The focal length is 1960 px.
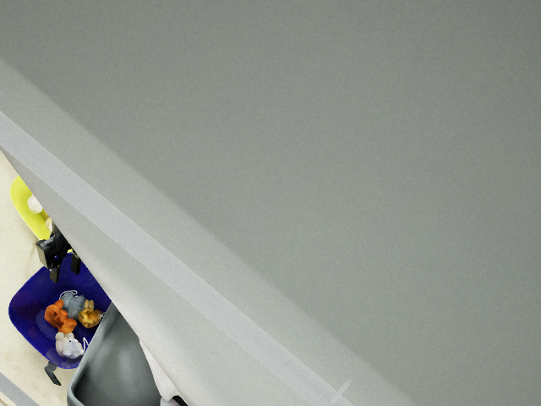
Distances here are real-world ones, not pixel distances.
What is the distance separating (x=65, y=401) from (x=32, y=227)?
0.350 metres

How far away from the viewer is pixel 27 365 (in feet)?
12.759

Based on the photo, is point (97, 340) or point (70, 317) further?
point (70, 317)

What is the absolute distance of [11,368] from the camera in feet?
12.741

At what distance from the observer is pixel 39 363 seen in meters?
3.894

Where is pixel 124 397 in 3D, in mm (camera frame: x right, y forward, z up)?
(-271, 3648, -360)

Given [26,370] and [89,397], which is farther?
[26,370]

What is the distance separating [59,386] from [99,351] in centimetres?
25.1

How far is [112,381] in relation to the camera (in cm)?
365.5

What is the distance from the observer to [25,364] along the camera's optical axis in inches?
153.12

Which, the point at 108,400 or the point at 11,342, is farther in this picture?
the point at 11,342

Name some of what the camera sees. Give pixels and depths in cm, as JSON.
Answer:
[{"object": "golden-brown plush", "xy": [90, 320], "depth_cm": 388.6}, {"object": "orange-brown plush toy", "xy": [60, 317], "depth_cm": 388.1}, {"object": "white plush toy", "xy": [66, 342], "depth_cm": 385.0}]

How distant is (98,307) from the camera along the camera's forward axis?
12.881 ft

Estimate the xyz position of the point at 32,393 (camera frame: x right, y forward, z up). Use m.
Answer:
(-0.469, 3.874, -0.376)

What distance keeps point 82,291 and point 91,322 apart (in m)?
0.078

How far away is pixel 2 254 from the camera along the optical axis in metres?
3.948

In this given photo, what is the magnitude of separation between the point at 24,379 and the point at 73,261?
0.846 ft

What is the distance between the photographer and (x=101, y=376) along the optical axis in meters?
3.656
